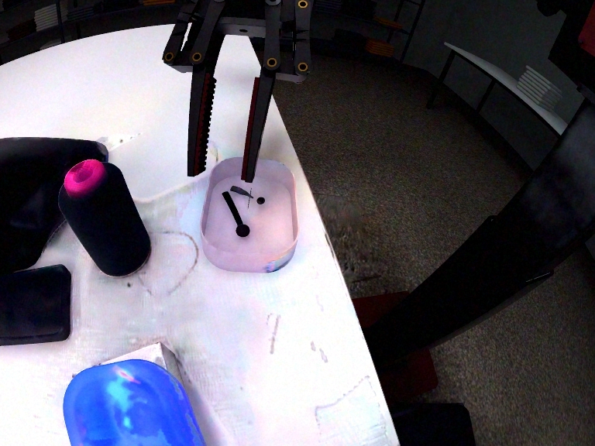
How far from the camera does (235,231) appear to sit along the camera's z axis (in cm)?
28.2

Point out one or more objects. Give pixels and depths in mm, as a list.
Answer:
- long white box (151, 352): 155 mm
- black yarn cone (86, 202): 158 mm
- black ball-ended stick (242, 231): 271 mm

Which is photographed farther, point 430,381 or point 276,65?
point 430,381

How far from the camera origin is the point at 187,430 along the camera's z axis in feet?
0.416

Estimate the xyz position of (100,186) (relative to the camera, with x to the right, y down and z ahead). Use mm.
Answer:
(-144, -27, 165)

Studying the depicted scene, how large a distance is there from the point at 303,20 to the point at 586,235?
0.525 m

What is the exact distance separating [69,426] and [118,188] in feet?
0.582

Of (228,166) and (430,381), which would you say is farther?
(430,381)

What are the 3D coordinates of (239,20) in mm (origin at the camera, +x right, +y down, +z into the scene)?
(-38, -132, 144)

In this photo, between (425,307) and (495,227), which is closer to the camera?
(495,227)

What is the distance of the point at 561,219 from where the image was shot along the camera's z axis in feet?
0.963

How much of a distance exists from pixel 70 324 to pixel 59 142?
0.275 m

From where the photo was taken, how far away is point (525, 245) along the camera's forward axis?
36.6cm

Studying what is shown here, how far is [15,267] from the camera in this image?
18.7cm

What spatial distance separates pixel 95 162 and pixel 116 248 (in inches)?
2.84

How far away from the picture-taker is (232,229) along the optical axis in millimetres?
284

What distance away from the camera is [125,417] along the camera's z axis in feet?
0.397

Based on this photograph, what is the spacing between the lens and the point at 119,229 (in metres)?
0.189
